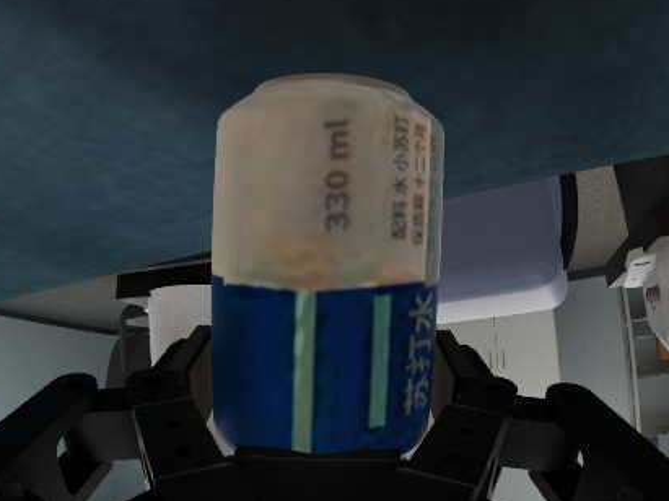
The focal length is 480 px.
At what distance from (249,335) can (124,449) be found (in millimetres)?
42

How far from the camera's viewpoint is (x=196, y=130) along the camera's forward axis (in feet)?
0.702

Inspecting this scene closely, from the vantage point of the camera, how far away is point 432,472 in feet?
0.225

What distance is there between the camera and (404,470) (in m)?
0.066

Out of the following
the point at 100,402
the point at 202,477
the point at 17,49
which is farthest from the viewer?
the point at 17,49

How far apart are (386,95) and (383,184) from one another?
2.3 cm

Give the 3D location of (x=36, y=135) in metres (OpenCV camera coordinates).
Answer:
(-0.147, -0.056, 0.203)

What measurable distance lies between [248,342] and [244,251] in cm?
2.2

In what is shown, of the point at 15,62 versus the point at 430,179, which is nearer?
the point at 430,179

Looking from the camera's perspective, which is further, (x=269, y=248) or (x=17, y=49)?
(x=17, y=49)

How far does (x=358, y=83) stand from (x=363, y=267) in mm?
46

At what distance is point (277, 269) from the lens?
11.0 centimetres

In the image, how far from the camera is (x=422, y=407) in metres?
0.125

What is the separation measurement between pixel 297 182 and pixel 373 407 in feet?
0.185

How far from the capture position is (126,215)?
1.020 feet

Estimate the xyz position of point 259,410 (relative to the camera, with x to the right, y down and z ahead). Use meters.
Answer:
(-0.018, 0.039, 0.114)

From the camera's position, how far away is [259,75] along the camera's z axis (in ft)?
0.582

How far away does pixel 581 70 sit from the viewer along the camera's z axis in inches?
6.71

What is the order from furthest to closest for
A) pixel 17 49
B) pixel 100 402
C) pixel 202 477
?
pixel 17 49, pixel 100 402, pixel 202 477

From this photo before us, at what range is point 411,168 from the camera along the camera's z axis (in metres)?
0.114

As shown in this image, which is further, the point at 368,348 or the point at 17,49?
the point at 17,49

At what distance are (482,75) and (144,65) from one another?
0.433ft

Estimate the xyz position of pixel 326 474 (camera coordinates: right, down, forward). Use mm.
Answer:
(-2, 38, 77)
